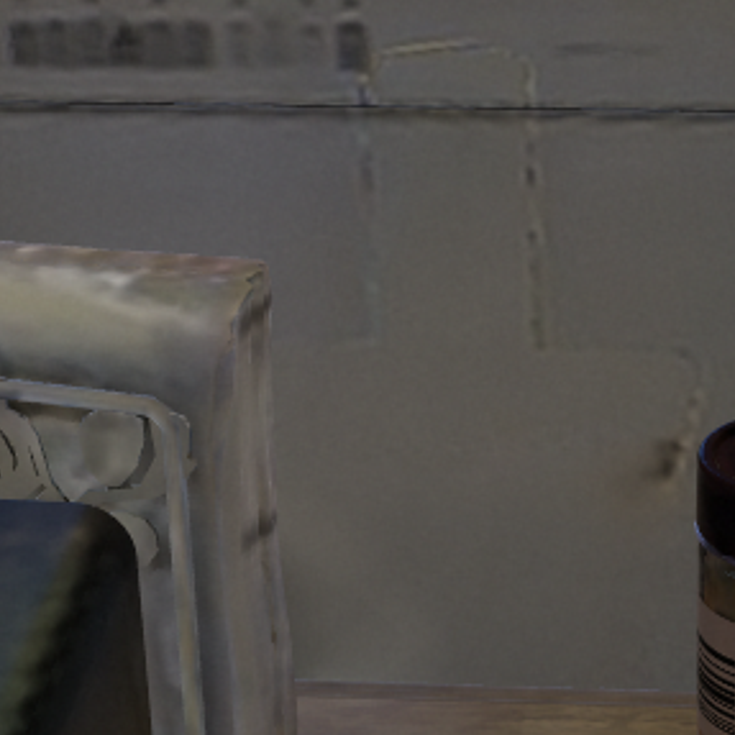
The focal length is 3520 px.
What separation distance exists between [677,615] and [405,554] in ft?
0.512

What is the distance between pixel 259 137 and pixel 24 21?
0.136m

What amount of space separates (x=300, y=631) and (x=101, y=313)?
120.5cm

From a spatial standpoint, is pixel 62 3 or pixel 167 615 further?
pixel 62 3

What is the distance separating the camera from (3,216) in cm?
190.2

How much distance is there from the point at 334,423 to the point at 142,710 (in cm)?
126.1

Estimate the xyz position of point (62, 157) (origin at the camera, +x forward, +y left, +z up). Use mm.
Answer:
(1881, 162, 112)

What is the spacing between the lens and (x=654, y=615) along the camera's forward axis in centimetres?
197.1

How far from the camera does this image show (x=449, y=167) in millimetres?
1857

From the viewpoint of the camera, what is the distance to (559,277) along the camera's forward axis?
1879mm

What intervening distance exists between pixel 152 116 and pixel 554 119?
212 mm

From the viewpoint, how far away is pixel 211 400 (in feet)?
2.640

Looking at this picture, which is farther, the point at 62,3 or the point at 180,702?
the point at 62,3

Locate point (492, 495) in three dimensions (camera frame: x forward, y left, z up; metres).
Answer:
(1.947, -0.069, -0.071)

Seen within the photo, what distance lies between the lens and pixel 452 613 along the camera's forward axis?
6.517 ft

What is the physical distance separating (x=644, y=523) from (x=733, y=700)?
105.4 centimetres

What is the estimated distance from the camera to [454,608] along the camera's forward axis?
1.984 meters

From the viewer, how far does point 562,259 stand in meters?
1.874

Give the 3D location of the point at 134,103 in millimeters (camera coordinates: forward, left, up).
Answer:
(1863, 123, 139)

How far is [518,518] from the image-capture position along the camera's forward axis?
1.952 m
